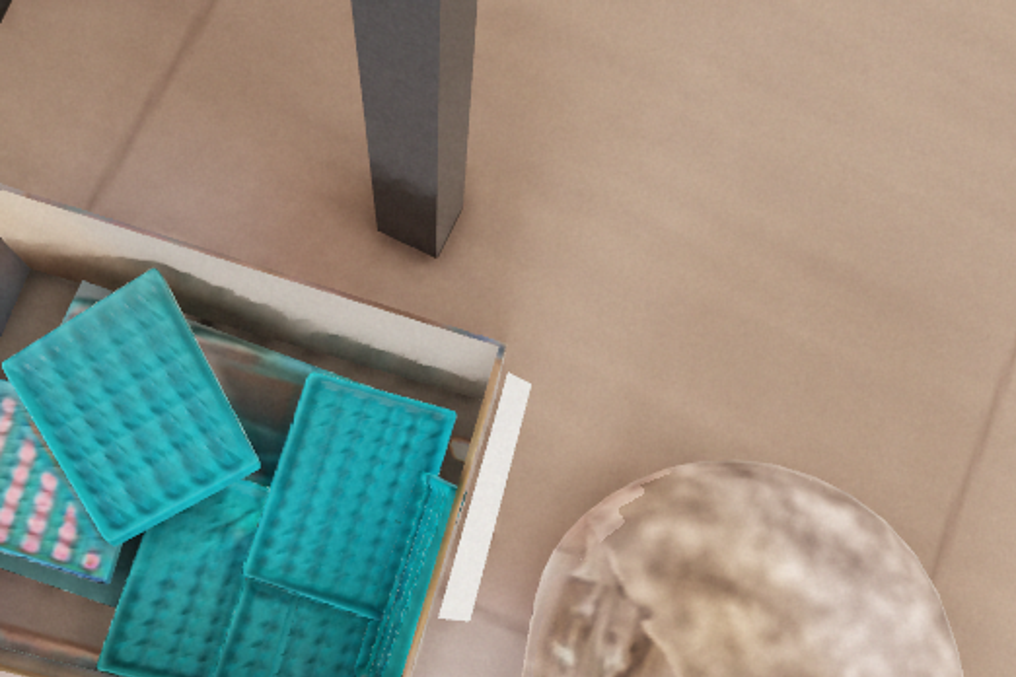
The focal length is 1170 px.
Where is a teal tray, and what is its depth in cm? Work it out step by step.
Location: (96, 413)
Edge pixels: (77, 314), (191, 505)
Apparent span = √((191 - 77)² + (505 - 314)²) = 222 px
Actual span ≈ 12.1 cm
Distance = focal length × actual span / apparent span = 1170 × 12.1 / 222 = 63.8 cm
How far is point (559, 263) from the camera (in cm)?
78.7
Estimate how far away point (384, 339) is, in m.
0.676
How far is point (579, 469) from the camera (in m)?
0.764
